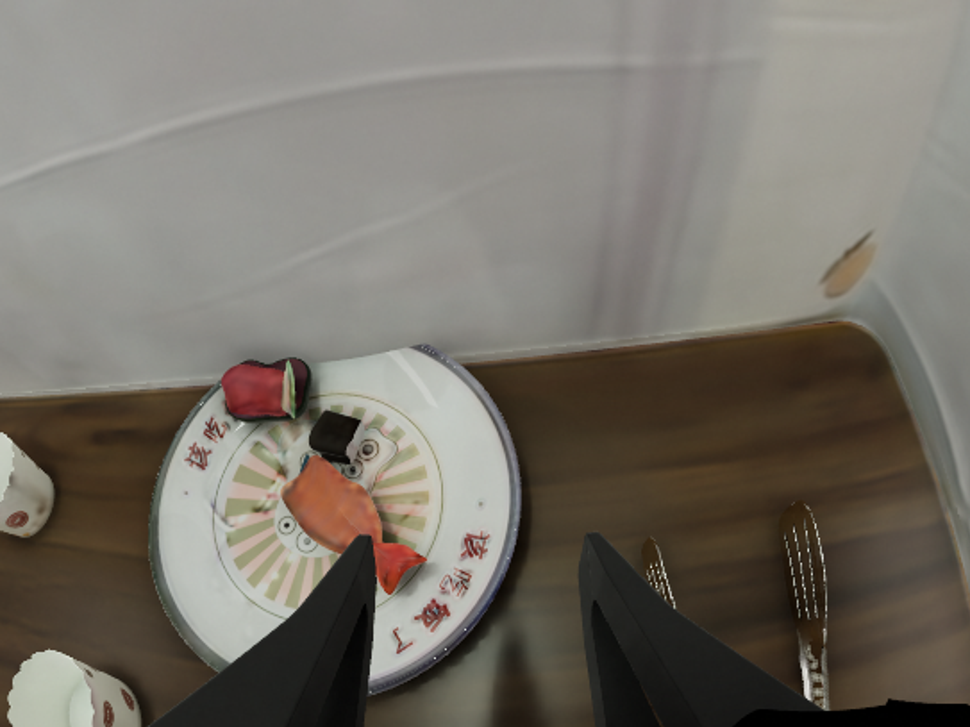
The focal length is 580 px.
Prompt: For the next grasp on the shrimp sushi located at column 331, row 518, shift left or shift right? Tell me briefly.
Response: Looks like left.

Prompt: Up or down, in the image from the gripper's camera, to point the fingers at the spot at column 540, row 701? Tell me briefly.
Response: Looks like down.

Prompt: Looking down the gripper's axis, how far ahead of the tips is the shrimp sushi located at column 331, row 518? Tell me briefly.
Response: 0.090 m more.

Prompt: Need depth of the red tuna sushi located at column 249, row 386 from the camera. Tell me briefly.
Response: It's roughly 0.287 m from the lens.

Prompt: What's the left-right separation from the fingertips to the red tuna sushi located at column 249, row 386? Tell me briefly.
Response: Something like 0.113 m left.

Prompt: Tell me how much farther the gripper must advance to line up with the spot at column 463, row 538. Tell me briefly.
Response: Around 0.093 m to go.

Prompt: Tell me how much farther the gripper must advance to line up with the spot at column 806, row 492. Tell me briefly.
Response: 0.094 m more.

